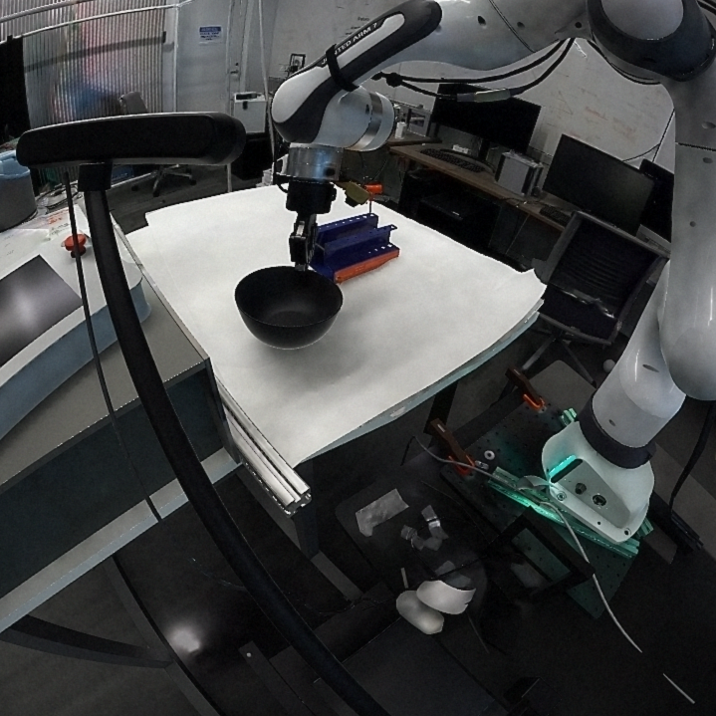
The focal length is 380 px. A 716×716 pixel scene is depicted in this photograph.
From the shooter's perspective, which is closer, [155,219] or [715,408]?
[715,408]

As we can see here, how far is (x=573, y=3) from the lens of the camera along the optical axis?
0.211 meters

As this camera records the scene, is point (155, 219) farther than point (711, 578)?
Yes

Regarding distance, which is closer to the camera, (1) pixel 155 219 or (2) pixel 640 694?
(2) pixel 640 694

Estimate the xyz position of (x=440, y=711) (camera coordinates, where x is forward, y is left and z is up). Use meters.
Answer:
(0.697, -0.174, -0.942)

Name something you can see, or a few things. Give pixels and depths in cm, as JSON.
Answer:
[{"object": "black bowl", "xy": [257, 300], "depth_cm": 63.6}, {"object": "white rounded gadget", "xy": [441, 598], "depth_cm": 39.1}]

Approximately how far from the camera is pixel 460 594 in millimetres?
393

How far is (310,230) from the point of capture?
60.0 cm

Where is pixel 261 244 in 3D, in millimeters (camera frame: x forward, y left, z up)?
(882, 238, 270)

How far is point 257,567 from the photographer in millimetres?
156

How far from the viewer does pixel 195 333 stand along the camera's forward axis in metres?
0.655

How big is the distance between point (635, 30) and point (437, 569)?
2.127 ft

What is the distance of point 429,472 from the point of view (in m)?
0.595

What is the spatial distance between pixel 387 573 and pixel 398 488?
139 millimetres

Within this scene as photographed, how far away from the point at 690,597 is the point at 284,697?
1.046 m

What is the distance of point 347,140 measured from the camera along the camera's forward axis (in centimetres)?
45.8

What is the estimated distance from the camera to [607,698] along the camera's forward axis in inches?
12.08

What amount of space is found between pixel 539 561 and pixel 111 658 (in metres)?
0.919
